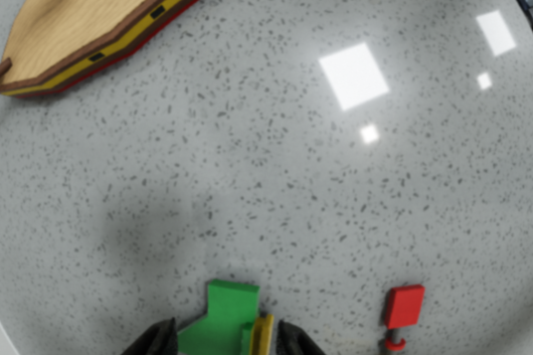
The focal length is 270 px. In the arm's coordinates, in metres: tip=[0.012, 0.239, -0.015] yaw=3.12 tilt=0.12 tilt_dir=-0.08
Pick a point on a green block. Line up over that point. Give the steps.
Green block: pixel (244, 330)
Spot straight below the gripper: (233, 308)
Offset right in the picture ≈ 0.006 m
Offset up in the picture ≈ -0.008 m
Picture right, in the arm's axes = (cos(yaw), sin(yaw)) = (cos(3.12), sin(3.12)) = (-1.000, 0.022)
Picture up, in the arm's axes = (-sin(yaw), cos(yaw)) = (-0.022, -1.000)
Move = offset right × picture right + offset up × picture up = 0.006 × (-1.000, 0.022) + (-0.008) × (-0.022, -1.000) = (-0.006, 0.008) m
Target = tip + move = (0.012, 0.239) + (-0.006, 0.008) = (0.006, 0.247) m
Length of the move = √((-0.006)² + 0.008²) = 0.010 m
Lined up before the move (within 0.02 m)? 0.010 < 0.02, so yes
